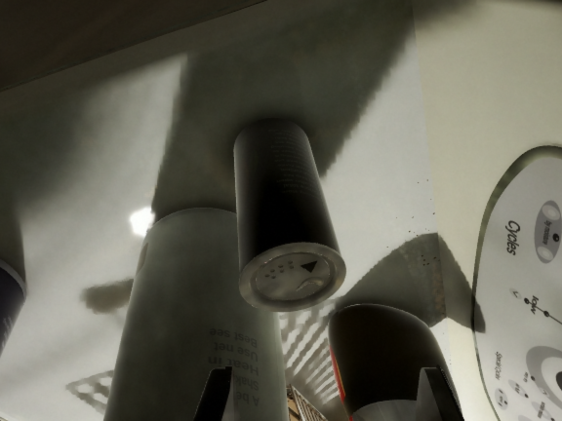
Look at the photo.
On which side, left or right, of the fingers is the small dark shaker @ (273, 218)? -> Left, no doubt.
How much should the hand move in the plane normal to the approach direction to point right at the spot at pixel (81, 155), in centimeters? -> You'd move 12.3 cm to the left and 4.4 cm up.
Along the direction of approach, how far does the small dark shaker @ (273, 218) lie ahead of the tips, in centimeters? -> 4.6 cm in the pointing direction.
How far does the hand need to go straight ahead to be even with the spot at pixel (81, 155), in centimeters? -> 10.9 cm.
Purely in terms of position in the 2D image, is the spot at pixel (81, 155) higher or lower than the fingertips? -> The spot at pixel (81, 155) is higher in the 2D image.
